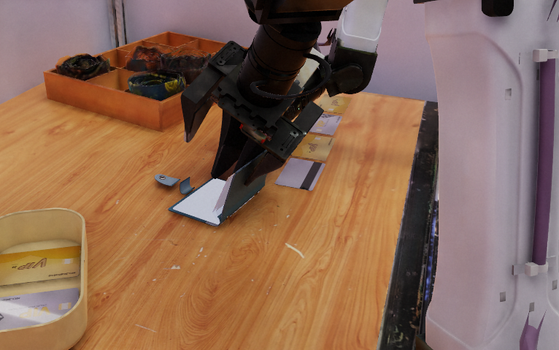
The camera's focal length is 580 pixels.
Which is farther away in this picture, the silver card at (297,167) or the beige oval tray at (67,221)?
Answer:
The silver card
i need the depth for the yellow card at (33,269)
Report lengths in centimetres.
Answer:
~60.2 centimeters
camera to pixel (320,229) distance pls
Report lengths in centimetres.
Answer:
~70.6 centimeters
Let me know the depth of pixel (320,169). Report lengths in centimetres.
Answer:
~83.8 centimeters
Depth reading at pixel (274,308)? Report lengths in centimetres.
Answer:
~57.7 centimeters
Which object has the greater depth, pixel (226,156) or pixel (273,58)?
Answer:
Pixel (226,156)
